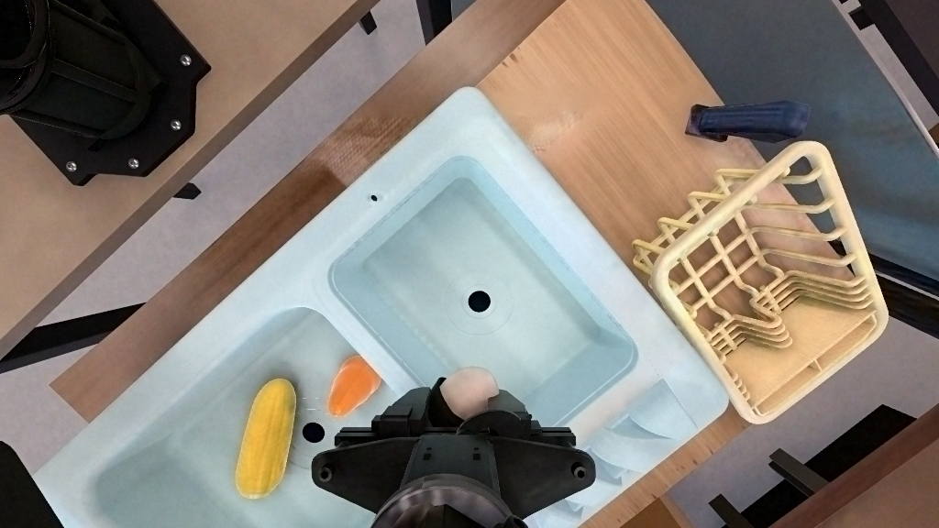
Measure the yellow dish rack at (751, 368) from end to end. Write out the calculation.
True size ≈ 16.8 cm
Endpoints: (716, 187), (843, 366)
Size in pixels = √((843 - 716)² + (366 - 187)²) = 219 px
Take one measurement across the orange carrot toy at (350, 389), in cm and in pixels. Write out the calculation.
True size ≈ 2.6 cm
Endpoints: (337, 375), (363, 402)
Size in pixels = √((363 - 337)² + (402 - 375)²) = 37 px
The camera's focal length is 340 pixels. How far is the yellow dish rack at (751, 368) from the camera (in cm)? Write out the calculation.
Distance = focal length · true size / size in pixels = 340 · 16.8 / 219 = 26.1 cm
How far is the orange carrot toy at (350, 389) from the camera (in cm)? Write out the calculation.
Distance = focal length · true size / size in pixels = 340 · 2.6 / 37 = 23.9 cm
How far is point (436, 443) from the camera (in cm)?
12.0
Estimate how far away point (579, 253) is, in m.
0.208
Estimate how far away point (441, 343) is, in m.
0.267
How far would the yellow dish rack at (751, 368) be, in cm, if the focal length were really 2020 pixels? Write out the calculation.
Distance = focal length · true size / size in pixels = 2020 · 16.8 / 219 = 155.0 cm
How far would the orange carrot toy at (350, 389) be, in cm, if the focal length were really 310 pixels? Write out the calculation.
Distance = focal length · true size / size in pixels = 310 · 2.6 / 37 = 21.8 cm
